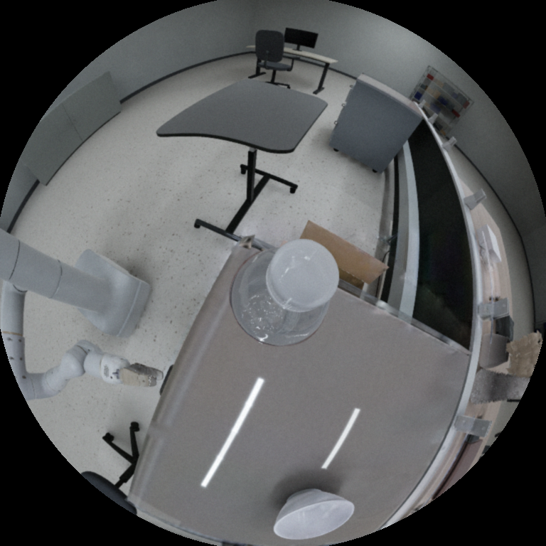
<question>How far is the clear water bottle located at (286, 313) from the rolling stool located at (136, 426) in cm? Return JSON.</question>
<answer>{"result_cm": 145.8}</answer>
<question>How far into the scene is the rolling stool located at (136, 426), counting from the camera in cm? Return JSON.</question>
<answer>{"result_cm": 72.2}</answer>
<question>What's the distance to the clear water bottle located at (286, 313) from the camera position in cm? Return JSON.</question>
<answer>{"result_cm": 8.4}</answer>
<question>What's nearer the camera in this picture, the spot at pixel (281, 138) or the spot at pixel (322, 367)? Return JSON.</question>
<answer>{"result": "spot at pixel (322, 367)"}</answer>
